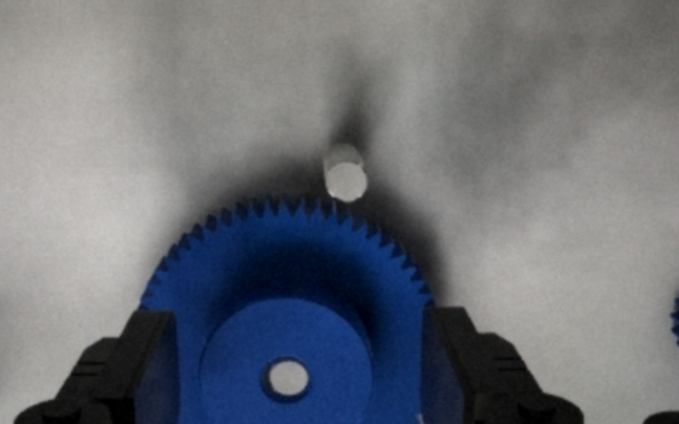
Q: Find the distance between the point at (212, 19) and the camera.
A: 16.7 cm.
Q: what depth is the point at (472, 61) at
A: 17.1 cm.
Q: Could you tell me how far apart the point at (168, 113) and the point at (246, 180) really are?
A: 2.0 cm.
